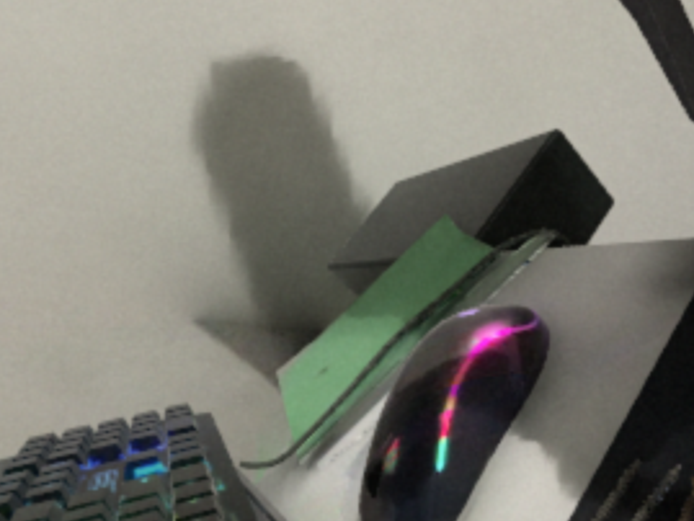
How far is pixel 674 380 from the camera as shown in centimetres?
21.3

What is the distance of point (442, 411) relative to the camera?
26.7 centimetres

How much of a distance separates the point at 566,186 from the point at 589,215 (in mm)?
34

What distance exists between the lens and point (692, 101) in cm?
14.1

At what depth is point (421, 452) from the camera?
0.262 meters

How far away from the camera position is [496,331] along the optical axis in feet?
0.931

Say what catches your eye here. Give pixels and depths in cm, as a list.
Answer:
- black gaming mouse (445, 424): 26.5 cm

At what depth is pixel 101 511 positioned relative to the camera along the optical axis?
271 millimetres

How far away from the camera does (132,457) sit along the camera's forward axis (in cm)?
34.5

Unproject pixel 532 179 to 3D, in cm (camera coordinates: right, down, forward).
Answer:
(15.3, -6.4, 48.4)

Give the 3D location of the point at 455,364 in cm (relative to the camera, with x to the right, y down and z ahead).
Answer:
(5.2, 4.8, 27.6)

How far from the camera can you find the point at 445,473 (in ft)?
0.851
